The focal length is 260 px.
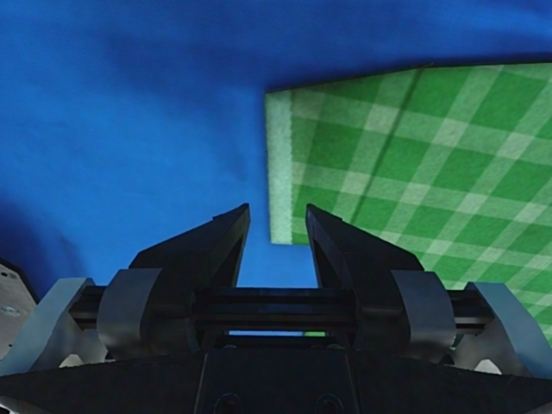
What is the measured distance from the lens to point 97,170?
16.7 cm

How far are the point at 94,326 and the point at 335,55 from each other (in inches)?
5.89

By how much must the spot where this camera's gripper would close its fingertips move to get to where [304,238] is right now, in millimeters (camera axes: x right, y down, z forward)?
(20, 23, 31)

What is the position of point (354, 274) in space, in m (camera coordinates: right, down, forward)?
(0.024, 0.021, 0.079)

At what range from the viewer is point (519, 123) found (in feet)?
0.460

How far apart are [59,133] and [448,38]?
0.698 ft

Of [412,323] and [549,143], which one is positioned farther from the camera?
[549,143]

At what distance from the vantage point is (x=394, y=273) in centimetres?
7.9

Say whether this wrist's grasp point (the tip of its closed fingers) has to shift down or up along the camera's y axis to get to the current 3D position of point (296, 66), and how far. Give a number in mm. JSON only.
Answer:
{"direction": "up", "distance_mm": 71}

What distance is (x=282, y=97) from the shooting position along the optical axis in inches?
5.31

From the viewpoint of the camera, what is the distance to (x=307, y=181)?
16.3cm

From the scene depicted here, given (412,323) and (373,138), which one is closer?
(412,323)

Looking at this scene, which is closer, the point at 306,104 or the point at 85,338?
the point at 85,338

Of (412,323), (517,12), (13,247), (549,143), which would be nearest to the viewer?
(412,323)

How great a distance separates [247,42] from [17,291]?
221 millimetres

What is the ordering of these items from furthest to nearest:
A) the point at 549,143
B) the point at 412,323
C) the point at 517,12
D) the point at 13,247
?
the point at 13,247, the point at 549,143, the point at 517,12, the point at 412,323

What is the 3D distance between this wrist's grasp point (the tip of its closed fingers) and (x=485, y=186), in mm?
130

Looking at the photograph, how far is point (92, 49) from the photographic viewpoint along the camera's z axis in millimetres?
128

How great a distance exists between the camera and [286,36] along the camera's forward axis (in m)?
0.124

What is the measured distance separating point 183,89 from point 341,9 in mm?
85

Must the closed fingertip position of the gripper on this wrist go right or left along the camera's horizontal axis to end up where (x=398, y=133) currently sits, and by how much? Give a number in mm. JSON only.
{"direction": "right", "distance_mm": 67}

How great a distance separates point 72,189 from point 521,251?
322 mm

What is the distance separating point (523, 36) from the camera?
0.401ft

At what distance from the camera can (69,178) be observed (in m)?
0.170

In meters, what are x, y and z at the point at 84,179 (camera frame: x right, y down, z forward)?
(-0.125, -0.018, 0.171)

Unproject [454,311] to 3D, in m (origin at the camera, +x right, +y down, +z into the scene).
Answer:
(0.054, 0.032, 0.079)
